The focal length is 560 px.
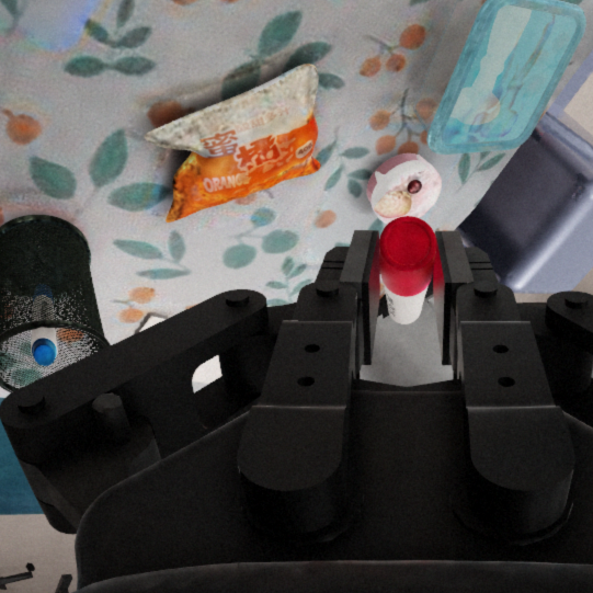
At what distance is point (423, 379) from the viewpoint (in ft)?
1.974

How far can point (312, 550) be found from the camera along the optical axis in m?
0.061

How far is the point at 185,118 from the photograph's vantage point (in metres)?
0.347

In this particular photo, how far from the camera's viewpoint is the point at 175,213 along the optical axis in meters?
0.403

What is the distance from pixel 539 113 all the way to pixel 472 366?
41.5cm

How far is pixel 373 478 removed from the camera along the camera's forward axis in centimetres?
7.0

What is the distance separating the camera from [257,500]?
2.42 inches

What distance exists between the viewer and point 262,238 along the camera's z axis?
1.592ft

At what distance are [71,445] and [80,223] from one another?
0.345m

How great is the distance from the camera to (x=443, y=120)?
383 millimetres

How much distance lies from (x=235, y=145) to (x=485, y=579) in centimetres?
35.9

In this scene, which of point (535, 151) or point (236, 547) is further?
point (535, 151)

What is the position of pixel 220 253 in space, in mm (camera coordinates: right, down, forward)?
(-65, -35, 481)

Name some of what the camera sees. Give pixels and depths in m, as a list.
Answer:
- blue lid (504,76): 0.375 m
- clear plastic box (443,59): 0.375 m
- pink round container (407,192): 0.460 m
- black pen holder (19,229): 0.368 m

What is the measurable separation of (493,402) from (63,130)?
13.33 inches

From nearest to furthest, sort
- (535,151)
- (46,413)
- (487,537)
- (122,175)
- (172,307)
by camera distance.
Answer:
(487,537) < (46,413) < (122,175) < (172,307) < (535,151)

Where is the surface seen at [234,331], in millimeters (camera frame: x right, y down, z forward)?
(-12, 7, 108)

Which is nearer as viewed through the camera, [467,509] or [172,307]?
[467,509]
